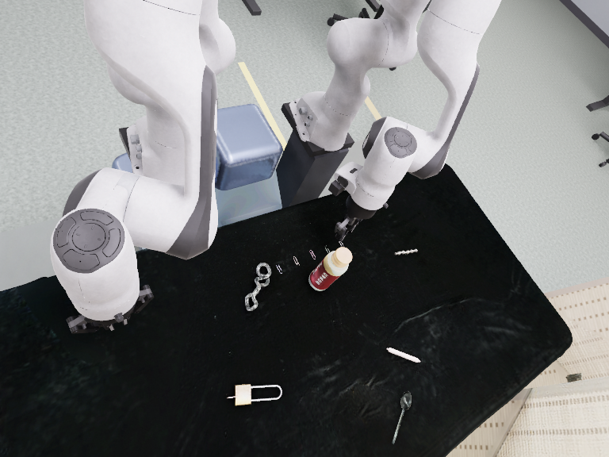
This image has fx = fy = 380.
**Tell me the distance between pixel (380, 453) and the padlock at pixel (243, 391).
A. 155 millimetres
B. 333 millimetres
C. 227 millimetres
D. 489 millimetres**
B

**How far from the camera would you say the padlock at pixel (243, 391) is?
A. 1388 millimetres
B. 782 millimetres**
B

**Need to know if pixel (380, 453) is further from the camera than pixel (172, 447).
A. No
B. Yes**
B

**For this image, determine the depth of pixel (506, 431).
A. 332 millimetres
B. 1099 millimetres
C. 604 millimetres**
B

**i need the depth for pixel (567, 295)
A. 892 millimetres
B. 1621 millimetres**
B

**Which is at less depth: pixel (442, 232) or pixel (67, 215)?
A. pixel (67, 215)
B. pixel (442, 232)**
A

